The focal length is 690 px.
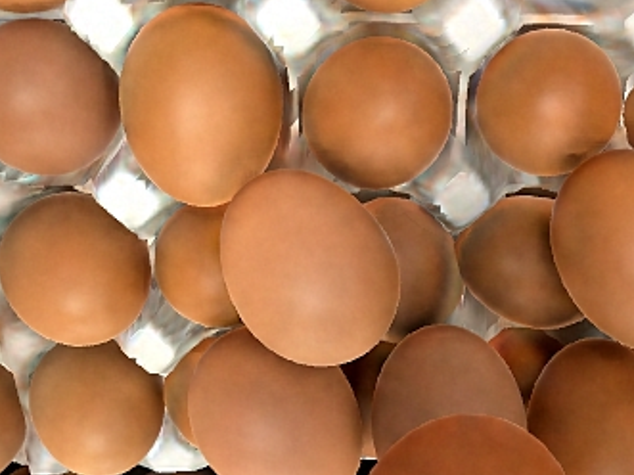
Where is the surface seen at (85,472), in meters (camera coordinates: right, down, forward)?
(-0.071, 0.073, 0.226)

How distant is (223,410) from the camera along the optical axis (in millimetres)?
184

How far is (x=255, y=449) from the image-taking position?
0.182m

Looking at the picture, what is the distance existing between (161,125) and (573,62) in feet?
0.349

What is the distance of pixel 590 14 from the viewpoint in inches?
7.26

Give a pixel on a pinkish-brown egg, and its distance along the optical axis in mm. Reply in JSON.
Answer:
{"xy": [20, 87], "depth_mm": 184}

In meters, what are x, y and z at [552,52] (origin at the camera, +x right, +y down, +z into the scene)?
(0.062, -0.048, 0.174)

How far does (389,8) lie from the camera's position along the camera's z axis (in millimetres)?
183

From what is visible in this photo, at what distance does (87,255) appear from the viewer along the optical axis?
20.7 centimetres

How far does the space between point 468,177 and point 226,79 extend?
72 mm

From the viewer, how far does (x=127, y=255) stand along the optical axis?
0.214m

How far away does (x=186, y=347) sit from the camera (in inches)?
9.04

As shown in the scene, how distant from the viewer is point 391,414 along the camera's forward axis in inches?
7.36
